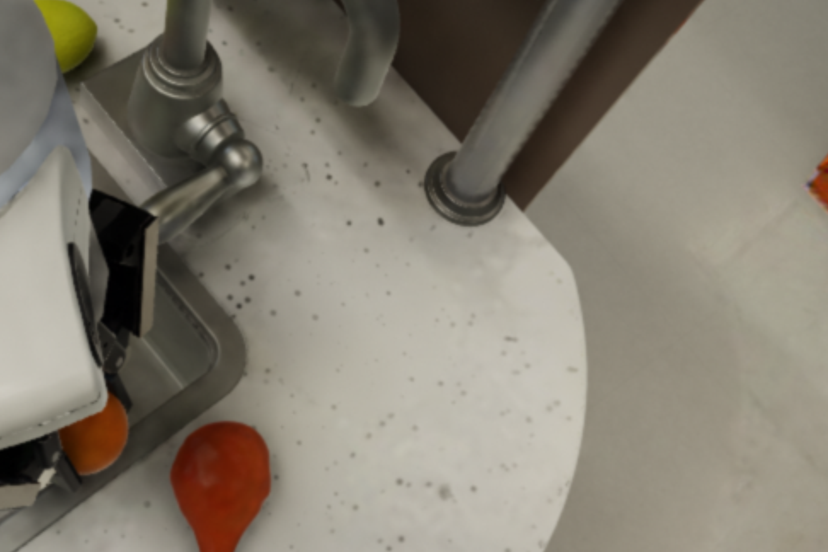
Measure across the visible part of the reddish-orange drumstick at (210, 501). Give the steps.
Physical span ≈ 4.0 cm
Endpoints: (170, 484), (253, 519)
Span in the image = √((253 − 170)² + (519 − 484)²) = 90 px
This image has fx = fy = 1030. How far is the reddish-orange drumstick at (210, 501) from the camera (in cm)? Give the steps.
Depth = focal length × physical span ÷ span in the image = 1030 × 4.0 ÷ 90 = 45.8 cm
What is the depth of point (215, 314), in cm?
51.0
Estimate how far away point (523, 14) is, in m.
0.48
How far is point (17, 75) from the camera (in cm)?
24.1
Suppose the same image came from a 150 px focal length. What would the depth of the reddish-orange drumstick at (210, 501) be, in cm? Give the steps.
Depth = focal length × physical span ÷ span in the image = 150 × 4.0 ÷ 90 = 6.7 cm
